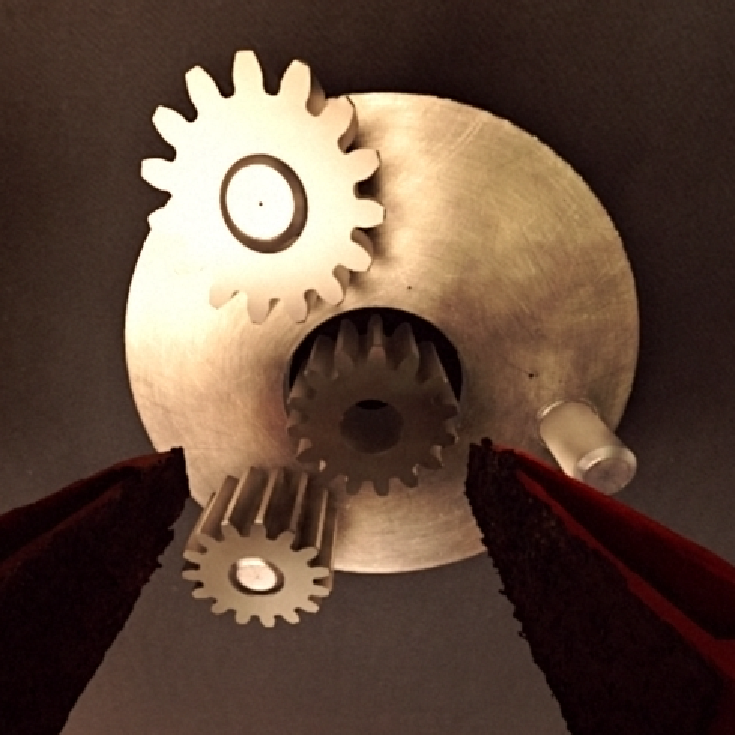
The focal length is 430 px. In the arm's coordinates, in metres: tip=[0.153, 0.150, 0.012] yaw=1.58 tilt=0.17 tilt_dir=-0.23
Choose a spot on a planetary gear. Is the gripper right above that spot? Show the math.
Planetary gear: at (415, 387)
Where the gripper would land: (332, 438)
Error right in the picture: about 0.019 m
Error up in the picture: about 0.014 m
Picture right, in the arm's axes = (cos(yaw), sin(yaw)) = (cos(1.58), sin(1.58)) = (-0.009, 1.000)
Picture up, in the arm's axes = (-sin(yaw), cos(yaw)) = (-1.000, -0.009)
Move = error right * picture right + error up * picture up = 0.019 * (-0.009, 1.000) + 0.014 * (-1.000, -0.009) = (-0.014, 0.019) m
Goal = tip + move = (0.153, 0.150) + (-0.014, 0.019) = (0.139, 0.169) m
Distance to move = sqrt((-0.014)^2 + 0.019^2) = 0.024 m
Lined up (within 0.02 m)? 0.024 >= 0.02, so no
